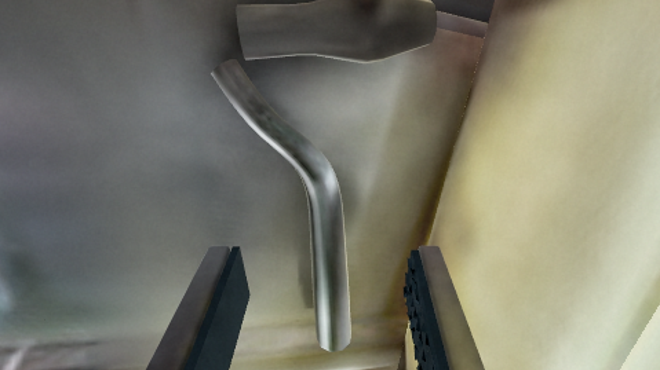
- how far in front of the tool tip is the spot at pixel (255, 55), along the approach
Answer in centimetres. Number only.
= 2.8
- how far in front of the tool tip is the spot at pixel (332, 207), along the approach
Answer in centimetres. Number only.
= 1.3
- Do you need to move left to be aligned with the spot at pixel (255, 55)?
= Yep.
- does the gripper's pointing line pass within 4 cm of the spot at pixel (332, 207)
= Yep.
